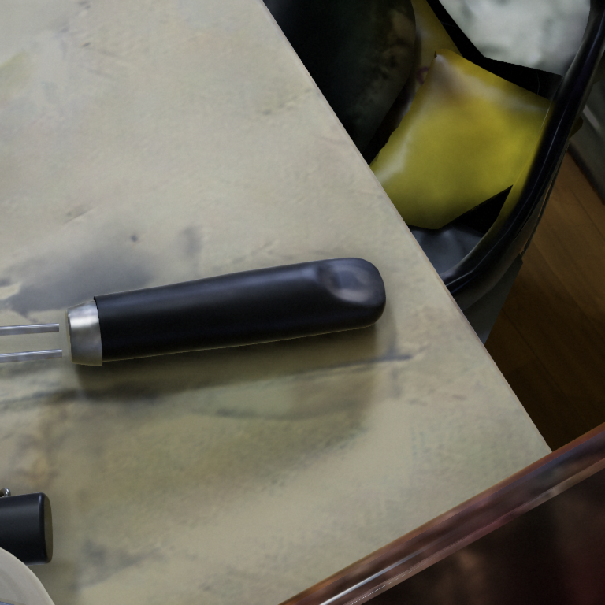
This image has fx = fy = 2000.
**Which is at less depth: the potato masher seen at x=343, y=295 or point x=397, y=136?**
the potato masher seen at x=343, y=295

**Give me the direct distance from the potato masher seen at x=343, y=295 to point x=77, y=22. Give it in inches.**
6.8 inches

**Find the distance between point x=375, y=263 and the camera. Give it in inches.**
32.8 inches

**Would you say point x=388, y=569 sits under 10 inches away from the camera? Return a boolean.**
false

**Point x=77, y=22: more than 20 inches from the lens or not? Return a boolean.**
true

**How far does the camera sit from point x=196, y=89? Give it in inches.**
33.7 inches

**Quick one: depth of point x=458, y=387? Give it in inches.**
32.2 inches

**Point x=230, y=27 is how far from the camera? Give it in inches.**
34.0 inches

